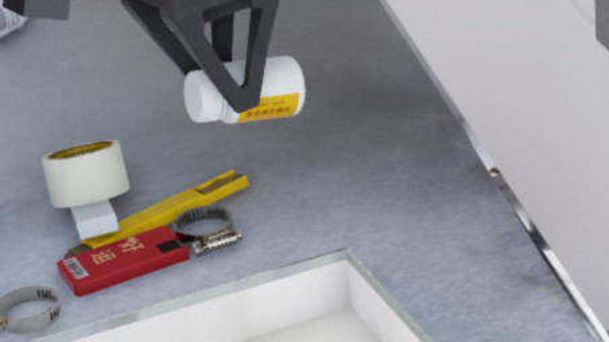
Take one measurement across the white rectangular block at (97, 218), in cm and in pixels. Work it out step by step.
Actual span ≈ 2.4 cm
Edge pixels: (74, 224), (114, 214)
Span in pixels = √((114 − 74)² + (224 − 214)²) = 41 px
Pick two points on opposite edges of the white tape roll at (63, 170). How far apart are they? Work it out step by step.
Actual span ≈ 4.8 cm
Edge pixels: (47, 183), (123, 164)
Span in pixels = √((123 − 47)² + (183 − 164)²) = 78 px
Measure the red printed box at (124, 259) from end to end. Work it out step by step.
Actual span ≈ 7.0 cm
Edge pixels: (63, 281), (179, 240)
Span in pixels = √((179 − 63)² + (281 − 240)²) = 123 px
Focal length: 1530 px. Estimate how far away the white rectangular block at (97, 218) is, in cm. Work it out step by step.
Depth = focal length × actual span ÷ span in pixels = 1530 × 2.4 ÷ 41 = 89.6 cm
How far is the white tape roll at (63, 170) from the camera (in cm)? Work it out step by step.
Depth = focal length × actual span ÷ span in pixels = 1530 × 4.8 ÷ 78 = 94.2 cm
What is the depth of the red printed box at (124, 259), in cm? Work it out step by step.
Depth = focal length × actual span ÷ span in pixels = 1530 × 7.0 ÷ 123 = 87.1 cm
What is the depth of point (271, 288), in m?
0.792
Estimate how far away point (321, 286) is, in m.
0.804
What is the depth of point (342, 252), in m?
0.802
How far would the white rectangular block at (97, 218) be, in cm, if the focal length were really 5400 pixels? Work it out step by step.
Depth = focal length × actual span ÷ span in pixels = 5400 × 2.4 ÷ 41 = 316.1 cm
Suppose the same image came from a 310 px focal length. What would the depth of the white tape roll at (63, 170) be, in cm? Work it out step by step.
Depth = focal length × actual span ÷ span in pixels = 310 × 4.8 ÷ 78 = 19.1 cm
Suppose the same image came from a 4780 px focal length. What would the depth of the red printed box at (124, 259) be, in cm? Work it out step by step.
Depth = focal length × actual span ÷ span in pixels = 4780 × 7.0 ÷ 123 = 272.0 cm
